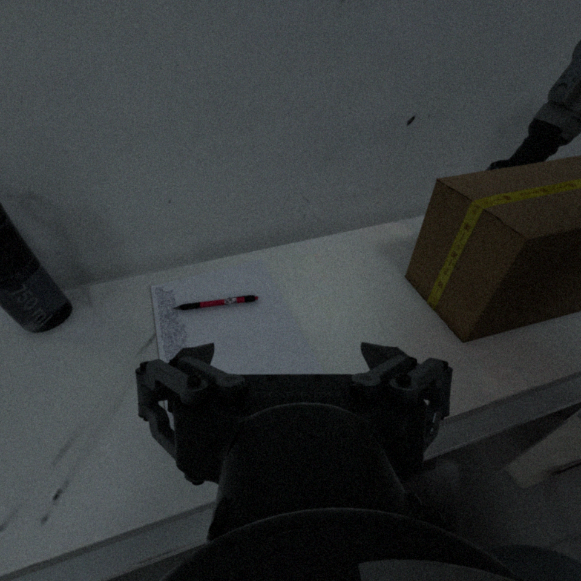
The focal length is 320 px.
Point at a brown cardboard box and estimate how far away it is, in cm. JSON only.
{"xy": [538, 272], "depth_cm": 38.9}
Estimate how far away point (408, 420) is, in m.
0.11
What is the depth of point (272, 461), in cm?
7.0
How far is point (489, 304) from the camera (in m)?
0.41
